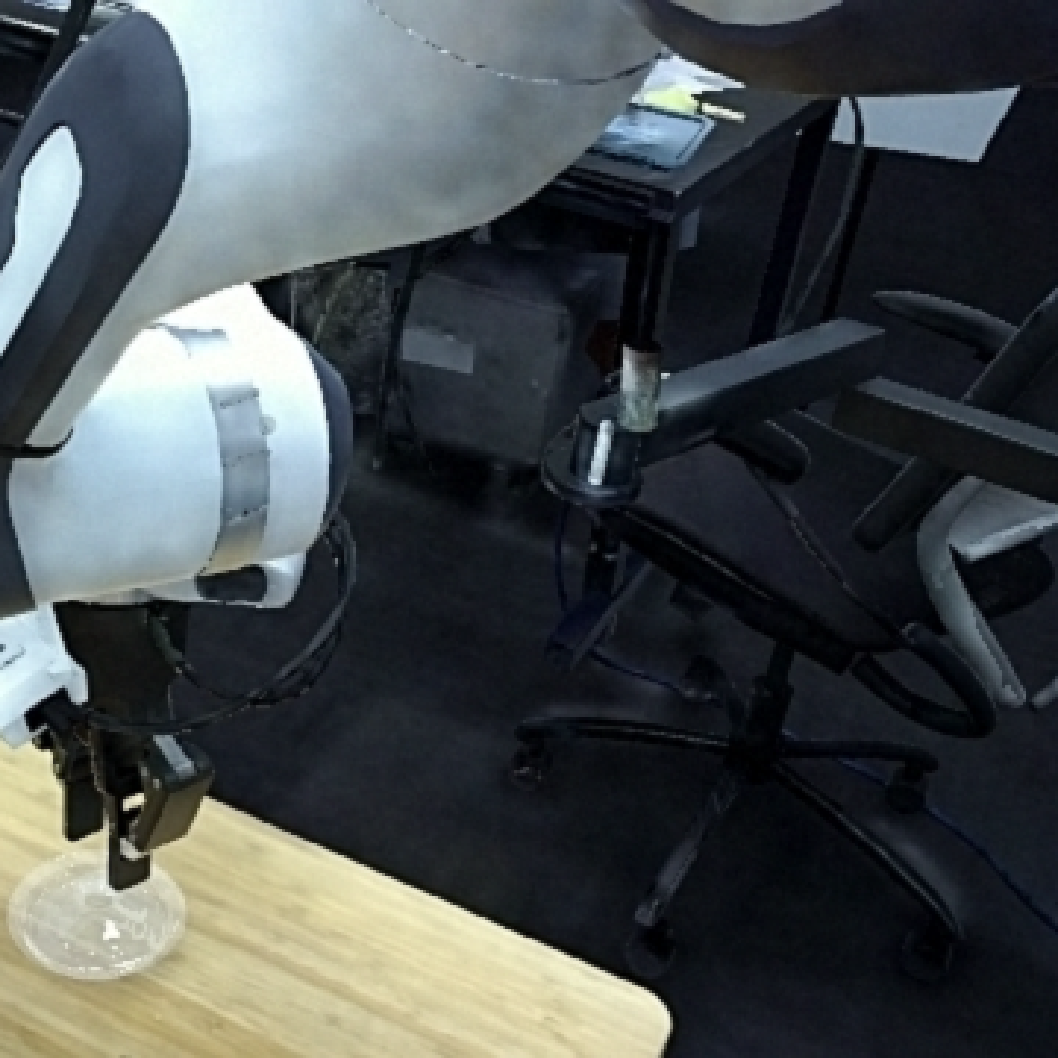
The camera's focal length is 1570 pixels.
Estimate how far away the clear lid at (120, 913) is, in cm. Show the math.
Real span ~ 9.0 cm
Edge pixels: (8, 913), (184, 913)
Span in pixels = 184 - 8 = 176 px
Depth = focal length * real span / span in pixels = 1570 * 9.0 / 176 = 80.3 cm
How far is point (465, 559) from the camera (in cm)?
267.4
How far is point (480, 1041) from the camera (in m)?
0.789
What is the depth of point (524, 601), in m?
2.579
